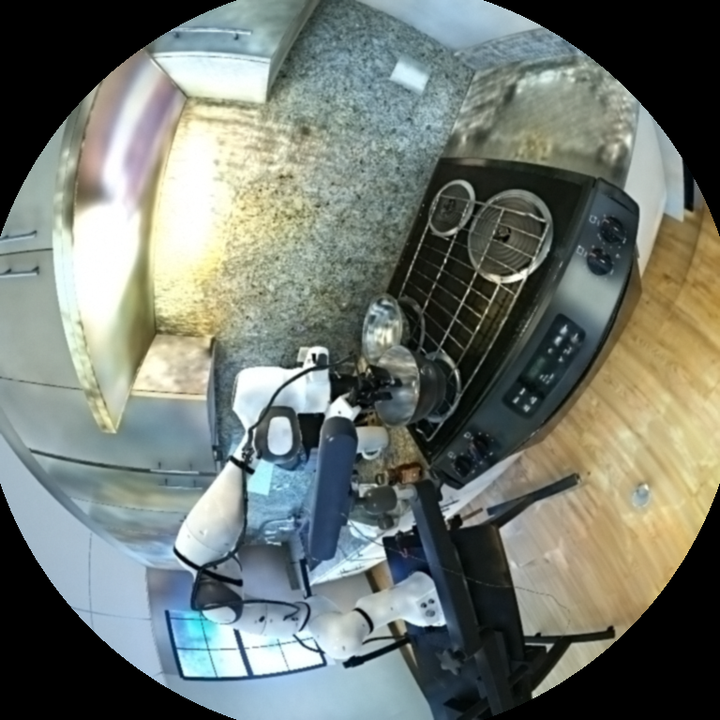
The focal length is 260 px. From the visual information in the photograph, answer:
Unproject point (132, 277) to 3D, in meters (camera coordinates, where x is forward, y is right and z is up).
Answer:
(0.450, -0.558, 0.204)

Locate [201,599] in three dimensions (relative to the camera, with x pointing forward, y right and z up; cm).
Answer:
(27.7, -29.8, -44.9)

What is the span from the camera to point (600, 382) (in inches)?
33.59

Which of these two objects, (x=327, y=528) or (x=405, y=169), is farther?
(x=405, y=169)

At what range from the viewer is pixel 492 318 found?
531 millimetres

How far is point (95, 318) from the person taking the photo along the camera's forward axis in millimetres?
303

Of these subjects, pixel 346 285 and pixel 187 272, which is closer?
pixel 187 272

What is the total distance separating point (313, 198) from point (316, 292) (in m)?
0.317

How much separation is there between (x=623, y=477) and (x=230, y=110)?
1.962 meters

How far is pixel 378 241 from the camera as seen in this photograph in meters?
0.816

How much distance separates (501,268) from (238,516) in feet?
2.437

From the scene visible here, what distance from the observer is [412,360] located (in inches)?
26.43

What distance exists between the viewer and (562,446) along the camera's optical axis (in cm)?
99.3

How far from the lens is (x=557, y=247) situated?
0.379 metres

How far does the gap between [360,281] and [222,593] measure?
3.146 feet

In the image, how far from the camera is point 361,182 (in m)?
0.672

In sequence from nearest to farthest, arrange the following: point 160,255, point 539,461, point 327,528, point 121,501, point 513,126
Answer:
point 327,528 → point 513,126 → point 160,255 → point 121,501 → point 539,461
